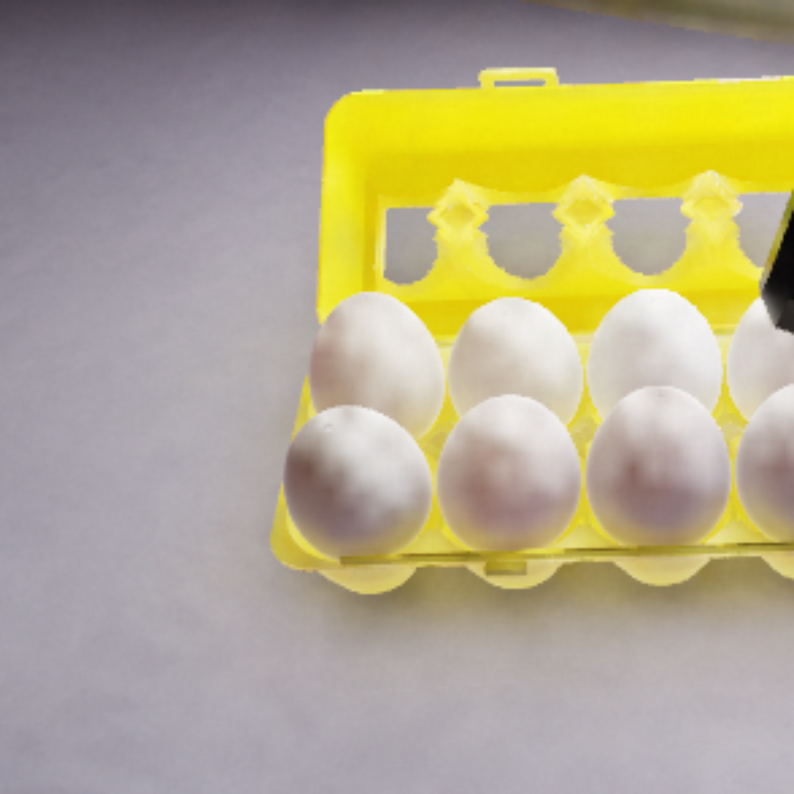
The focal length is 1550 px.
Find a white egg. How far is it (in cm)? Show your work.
Pixel: (347, 457)
Opposite edges: (346, 405), (367, 555)
Apparent span = sqrt((367 - 346)^2 + (555 - 405)^2) = 151 px
Physical span ≈ 4.3 cm
Depth = focal length * physical span / apparent span = 1550 * 4.3 / 151 = 44.1 cm
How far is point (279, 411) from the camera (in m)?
0.53
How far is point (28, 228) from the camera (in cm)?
61.7
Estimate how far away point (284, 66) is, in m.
0.70
